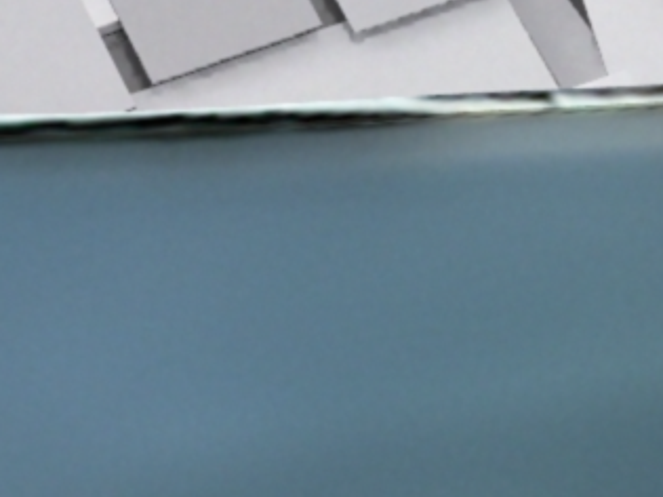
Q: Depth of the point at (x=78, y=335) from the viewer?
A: 70.1 cm.
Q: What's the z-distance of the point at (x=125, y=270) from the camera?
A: 68.9 cm.
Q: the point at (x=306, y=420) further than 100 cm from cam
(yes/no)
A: No.
